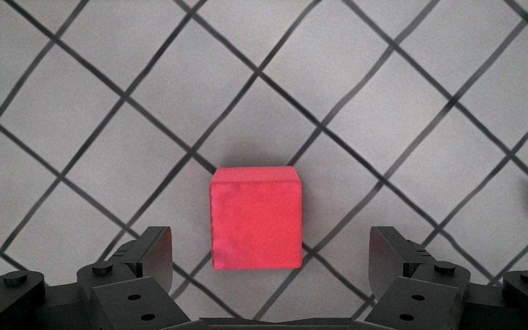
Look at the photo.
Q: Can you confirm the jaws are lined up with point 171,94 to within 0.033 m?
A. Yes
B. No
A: B.
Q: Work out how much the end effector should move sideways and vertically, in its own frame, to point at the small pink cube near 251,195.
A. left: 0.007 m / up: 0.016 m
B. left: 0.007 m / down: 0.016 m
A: A.
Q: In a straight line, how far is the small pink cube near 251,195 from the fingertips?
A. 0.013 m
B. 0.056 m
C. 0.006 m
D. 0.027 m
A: D.
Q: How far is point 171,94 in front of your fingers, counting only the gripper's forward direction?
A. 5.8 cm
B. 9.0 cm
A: A.
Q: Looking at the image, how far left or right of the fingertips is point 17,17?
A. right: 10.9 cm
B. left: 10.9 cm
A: B.
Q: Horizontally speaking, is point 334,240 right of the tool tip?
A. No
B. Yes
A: B.
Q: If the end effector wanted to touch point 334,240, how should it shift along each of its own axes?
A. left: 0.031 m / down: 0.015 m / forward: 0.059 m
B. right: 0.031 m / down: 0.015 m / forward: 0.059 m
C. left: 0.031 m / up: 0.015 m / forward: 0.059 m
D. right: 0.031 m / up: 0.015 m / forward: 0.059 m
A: B.
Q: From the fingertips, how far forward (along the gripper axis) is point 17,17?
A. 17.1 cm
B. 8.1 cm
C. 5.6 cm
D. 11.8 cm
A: C.
